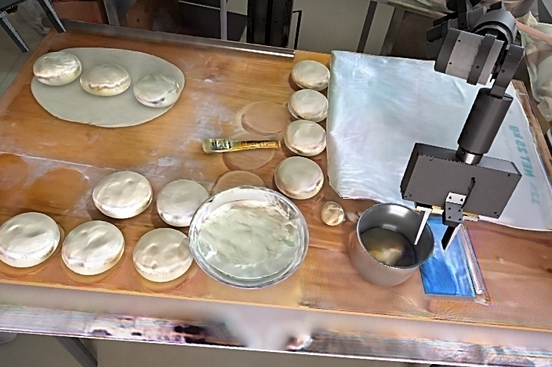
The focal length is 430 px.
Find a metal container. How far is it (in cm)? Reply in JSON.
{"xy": [392, 252], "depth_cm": 79.1}
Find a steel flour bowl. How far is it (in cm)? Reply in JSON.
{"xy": [257, 237], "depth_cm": 76.8}
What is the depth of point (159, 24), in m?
2.055
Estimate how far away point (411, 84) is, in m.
1.073
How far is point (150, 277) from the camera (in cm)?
71.1
